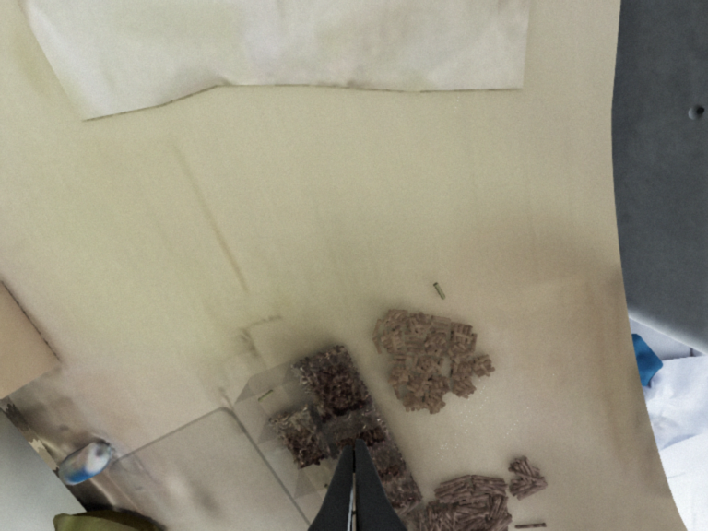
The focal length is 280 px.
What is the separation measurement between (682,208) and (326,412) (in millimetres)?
293

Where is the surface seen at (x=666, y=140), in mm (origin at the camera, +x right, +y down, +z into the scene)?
(231, -92, 207)

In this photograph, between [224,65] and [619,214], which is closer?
[224,65]

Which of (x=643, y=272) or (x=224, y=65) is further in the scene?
(x=643, y=272)

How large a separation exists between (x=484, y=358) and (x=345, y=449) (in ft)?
0.29

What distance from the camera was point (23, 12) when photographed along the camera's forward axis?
0.361 ft

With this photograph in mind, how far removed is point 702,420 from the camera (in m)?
0.44

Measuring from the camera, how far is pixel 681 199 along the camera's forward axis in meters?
0.21

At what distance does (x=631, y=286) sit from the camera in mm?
271

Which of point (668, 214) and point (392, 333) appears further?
point (668, 214)

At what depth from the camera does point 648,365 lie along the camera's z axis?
0.40 metres

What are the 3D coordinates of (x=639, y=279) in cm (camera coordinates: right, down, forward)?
(26.5, 1.3, 26.0)

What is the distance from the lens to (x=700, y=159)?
0.19 m

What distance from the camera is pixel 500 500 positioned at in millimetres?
175

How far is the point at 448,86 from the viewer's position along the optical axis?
0.12 meters

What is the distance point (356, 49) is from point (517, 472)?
9.41 inches

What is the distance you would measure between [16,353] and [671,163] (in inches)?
16.70

